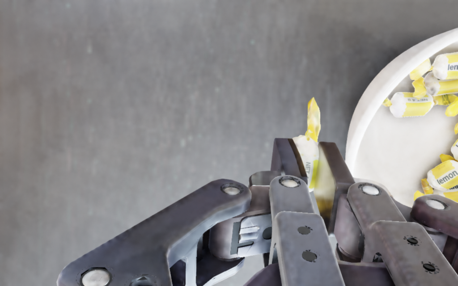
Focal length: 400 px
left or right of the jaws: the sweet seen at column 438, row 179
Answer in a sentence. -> The sweet seen at column 438, row 179 lies to the gripper's right.
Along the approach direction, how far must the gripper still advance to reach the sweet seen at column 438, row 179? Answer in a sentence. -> Looking down the gripper's axis, the fingertips are behind the sweet seen at column 438, row 179 by 0.087 m.
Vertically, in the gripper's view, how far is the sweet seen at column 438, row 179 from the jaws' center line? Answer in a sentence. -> The up/down offset of the sweet seen at column 438, row 179 from the tool axis, in the tool frame, is 0.055 m down.
